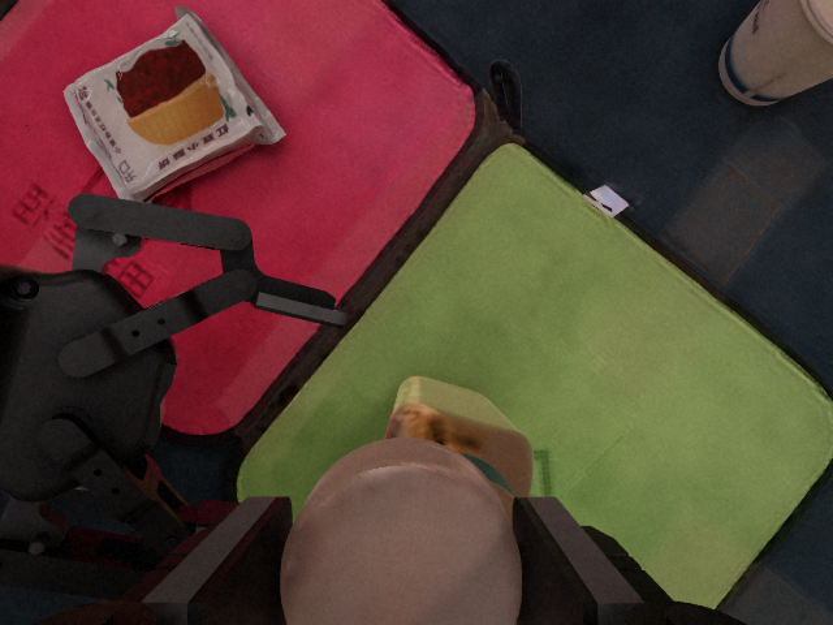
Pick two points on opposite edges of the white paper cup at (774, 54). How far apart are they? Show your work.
Real size ≈ 5.5 cm
Endpoints: (754, 8), (792, 94)
Size in the image = √((792 - 754)² + (94 - 8)²) = 94 px
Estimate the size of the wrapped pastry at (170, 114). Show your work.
Real size ≈ 9.9 cm
Endpoints: (101, 165), (236, 66)
Size in the image = √((236 - 101)² + (165 - 66)²) = 167 px
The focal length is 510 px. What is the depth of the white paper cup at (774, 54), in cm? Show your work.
Depth = focal length · real size / size in the image = 510 · 5.5 / 94 = 29.8 cm
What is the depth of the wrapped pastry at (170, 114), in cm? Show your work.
Depth = focal length · real size / size in the image = 510 · 9.9 / 167 = 30.2 cm
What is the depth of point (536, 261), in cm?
32.2
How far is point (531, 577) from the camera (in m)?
0.076
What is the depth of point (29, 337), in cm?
17.2
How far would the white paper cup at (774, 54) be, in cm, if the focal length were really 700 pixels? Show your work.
Depth = focal length · real size / size in the image = 700 · 5.5 / 94 = 41.0 cm
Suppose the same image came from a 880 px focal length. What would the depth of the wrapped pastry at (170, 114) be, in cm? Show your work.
Depth = focal length · real size / size in the image = 880 · 9.9 / 167 = 52.2 cm
